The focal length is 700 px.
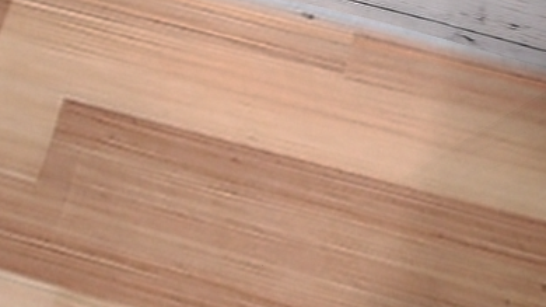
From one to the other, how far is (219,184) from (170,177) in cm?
1.6

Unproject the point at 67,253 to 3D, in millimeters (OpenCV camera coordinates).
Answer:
(-66, 32, 227)

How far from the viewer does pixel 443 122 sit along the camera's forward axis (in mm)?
233

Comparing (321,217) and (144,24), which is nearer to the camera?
(321,217)

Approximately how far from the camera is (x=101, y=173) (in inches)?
9.22

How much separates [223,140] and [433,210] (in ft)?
0.239

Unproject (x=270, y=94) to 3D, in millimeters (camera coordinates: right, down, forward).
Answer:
(-1, -20, 239)

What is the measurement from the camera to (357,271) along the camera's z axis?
0.221 m

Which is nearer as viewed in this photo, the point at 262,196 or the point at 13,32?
the point at 262,196

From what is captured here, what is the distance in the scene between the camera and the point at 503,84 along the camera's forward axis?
23.6 centimetres

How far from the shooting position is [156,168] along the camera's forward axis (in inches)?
9.20

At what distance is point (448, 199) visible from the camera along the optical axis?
0.741 feet

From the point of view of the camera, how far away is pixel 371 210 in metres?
0.226

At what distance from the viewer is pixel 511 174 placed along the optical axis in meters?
0.227

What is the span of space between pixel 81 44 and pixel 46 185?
0.168 ft

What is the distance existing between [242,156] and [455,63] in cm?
7.9

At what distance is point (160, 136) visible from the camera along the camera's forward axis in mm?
237

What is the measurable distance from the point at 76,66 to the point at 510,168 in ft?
0.493

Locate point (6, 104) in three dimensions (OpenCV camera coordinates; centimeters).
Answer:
(-9.1, -1.7, 24.3)

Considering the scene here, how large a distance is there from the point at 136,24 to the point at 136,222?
2.76 inches

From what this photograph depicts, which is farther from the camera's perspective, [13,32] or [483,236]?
[13,32]
